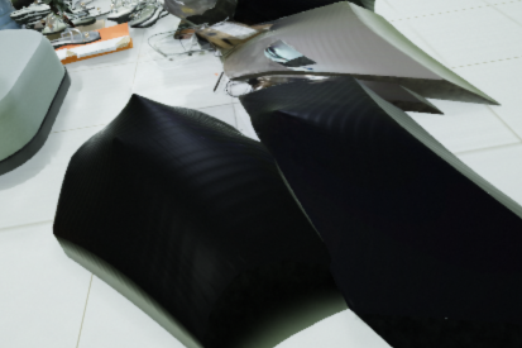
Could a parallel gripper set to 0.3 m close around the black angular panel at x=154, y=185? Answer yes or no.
No.
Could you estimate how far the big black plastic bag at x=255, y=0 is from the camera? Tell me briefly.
Approximately 1.62 m.
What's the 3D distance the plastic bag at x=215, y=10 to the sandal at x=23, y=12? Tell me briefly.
Roughly 1.01 m.
